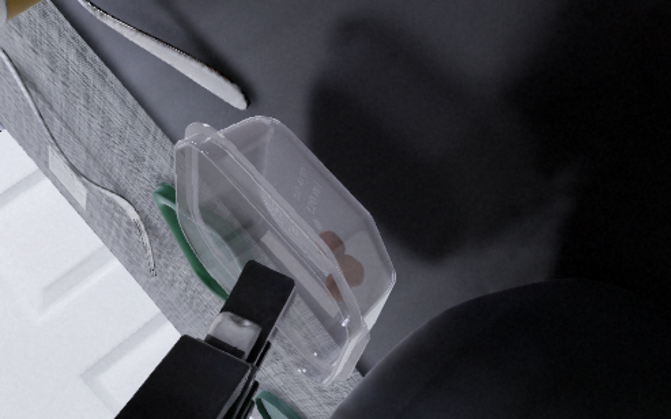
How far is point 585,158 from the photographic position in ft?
0.67

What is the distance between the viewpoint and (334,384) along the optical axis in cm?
47.5

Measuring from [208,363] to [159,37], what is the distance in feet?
0.47

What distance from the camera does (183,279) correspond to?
1.951 ft

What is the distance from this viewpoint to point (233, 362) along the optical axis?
291 millimetres

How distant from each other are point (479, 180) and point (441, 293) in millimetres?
74

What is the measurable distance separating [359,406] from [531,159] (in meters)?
0.08

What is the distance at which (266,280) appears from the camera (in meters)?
0.33

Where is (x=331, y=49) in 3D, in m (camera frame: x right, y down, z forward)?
(-0.001, -0.048, 0.260)

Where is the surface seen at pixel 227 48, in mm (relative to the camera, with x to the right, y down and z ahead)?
(-39, -58, 313)

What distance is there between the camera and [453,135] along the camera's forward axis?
239 millimetres

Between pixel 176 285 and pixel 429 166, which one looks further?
pixel 176 285

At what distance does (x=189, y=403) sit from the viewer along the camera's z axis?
27.0 cm

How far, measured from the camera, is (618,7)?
0.17m

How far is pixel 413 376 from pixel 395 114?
0.09 meters
